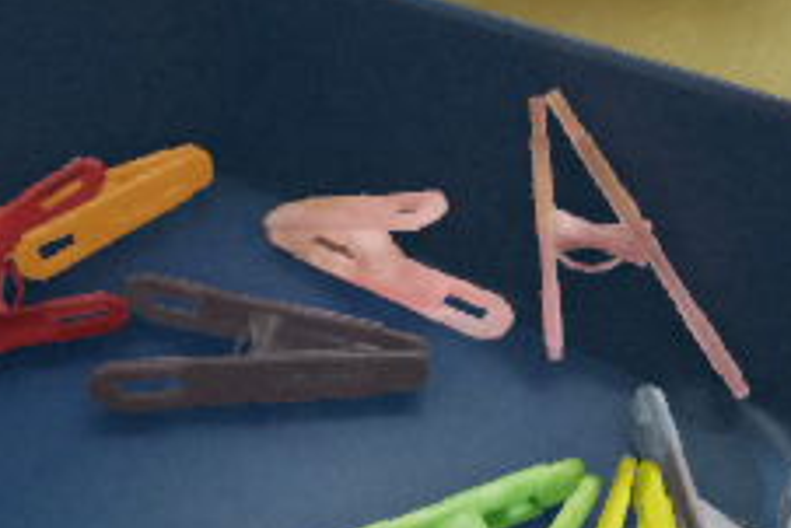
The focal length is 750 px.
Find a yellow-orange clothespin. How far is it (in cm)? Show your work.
Location: (134, 197)
Endpoints: (14, 260), (206, 151)
Size in the image = √((206 - 14)² + (260 - 151)²) = 221 px
True size ≈ 6.0 cm
Depth = focal length × true size / size in the image = 750 × 6.0 / 221 = 20.4 cm
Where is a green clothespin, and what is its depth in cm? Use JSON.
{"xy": [432, 526], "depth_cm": 13.5}
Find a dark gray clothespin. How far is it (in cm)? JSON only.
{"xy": [390, 358], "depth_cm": 16.4}
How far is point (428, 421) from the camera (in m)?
0.17
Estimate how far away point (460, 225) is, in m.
0.21
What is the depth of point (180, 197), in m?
0.22
